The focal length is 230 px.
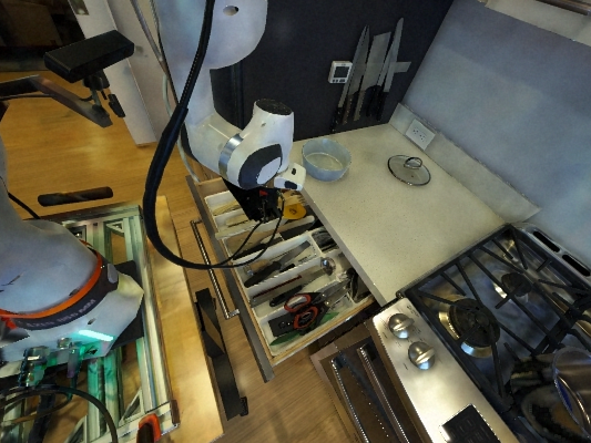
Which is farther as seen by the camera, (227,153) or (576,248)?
(576,248)

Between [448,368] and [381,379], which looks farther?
[381,379]

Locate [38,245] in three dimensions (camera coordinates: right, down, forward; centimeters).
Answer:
(-27.3, 2.6, 25.2)

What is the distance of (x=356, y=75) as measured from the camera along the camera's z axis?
2.691 ft

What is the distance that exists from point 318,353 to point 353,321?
385mm

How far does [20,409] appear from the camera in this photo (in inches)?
15.03

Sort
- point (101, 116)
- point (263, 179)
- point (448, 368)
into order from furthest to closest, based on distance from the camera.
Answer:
point (448, 368)
point (101, 116)
point (263, 179)

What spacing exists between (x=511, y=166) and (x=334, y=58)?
708mm

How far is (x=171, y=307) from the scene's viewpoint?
1.728 feet

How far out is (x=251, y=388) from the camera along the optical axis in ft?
3.87

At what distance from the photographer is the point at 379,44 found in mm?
771

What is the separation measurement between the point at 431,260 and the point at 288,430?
106.5 centimetres

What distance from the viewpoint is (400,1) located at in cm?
70.4

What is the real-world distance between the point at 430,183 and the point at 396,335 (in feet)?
2.08

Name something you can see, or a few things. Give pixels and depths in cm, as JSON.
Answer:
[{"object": "oven door", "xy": [358, 426], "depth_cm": 78.3}, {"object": "stovetop", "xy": [503, 398], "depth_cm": 46.2}, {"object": "open drawer", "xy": [242, 306], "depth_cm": 57.8}]

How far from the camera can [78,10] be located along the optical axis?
135.0 cm

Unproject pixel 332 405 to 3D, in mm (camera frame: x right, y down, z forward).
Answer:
(187, 943, 1184)

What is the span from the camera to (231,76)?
0.66 m
